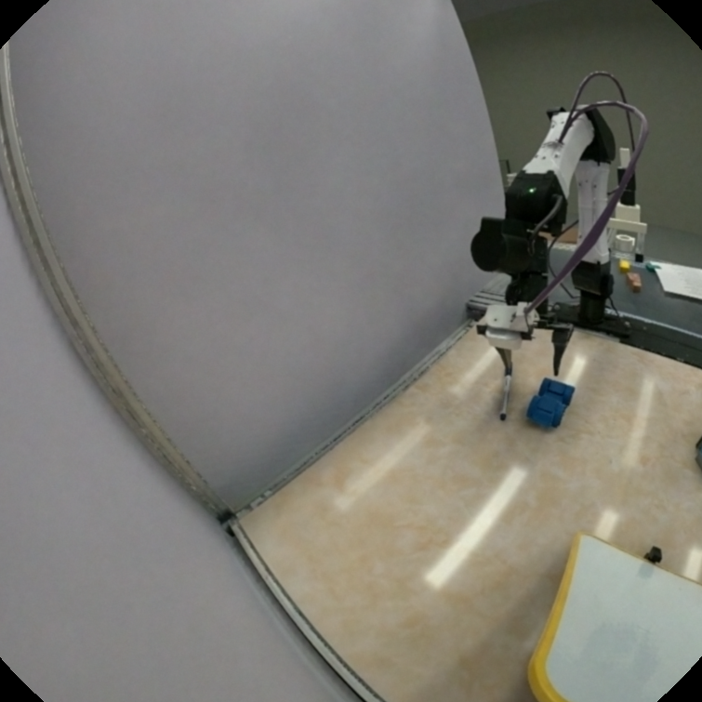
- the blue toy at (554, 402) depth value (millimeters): 403
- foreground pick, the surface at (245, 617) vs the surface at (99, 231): surface at (245, 617)
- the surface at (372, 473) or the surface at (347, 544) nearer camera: surface at (347, 544)
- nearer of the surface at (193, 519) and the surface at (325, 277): surface at (193, 519)
